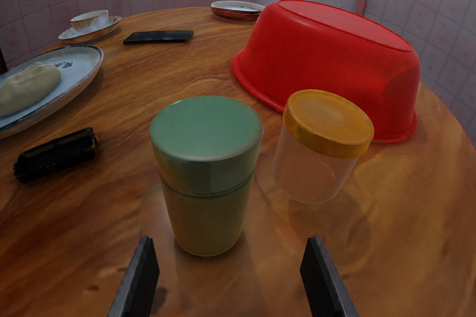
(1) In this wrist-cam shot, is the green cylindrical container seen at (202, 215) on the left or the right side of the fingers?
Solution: Left, no doubt.
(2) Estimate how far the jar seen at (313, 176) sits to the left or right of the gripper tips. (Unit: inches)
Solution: 3.0 inches to the right, roughly.
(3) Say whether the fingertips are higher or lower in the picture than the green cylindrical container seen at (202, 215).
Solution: In the picture, the fingertips appear lower than the green cylindrical container seen at (202, 215).
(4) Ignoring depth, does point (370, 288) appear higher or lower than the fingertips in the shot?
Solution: Point (370, 288) is lower in the shot.
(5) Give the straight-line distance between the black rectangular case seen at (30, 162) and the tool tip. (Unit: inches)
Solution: 12.1 inches from the fingertips.
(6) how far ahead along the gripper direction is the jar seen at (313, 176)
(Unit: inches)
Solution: Approximately 3.6 inches.
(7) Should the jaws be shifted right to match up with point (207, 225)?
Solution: No
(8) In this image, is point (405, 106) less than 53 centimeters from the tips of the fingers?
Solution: Yes
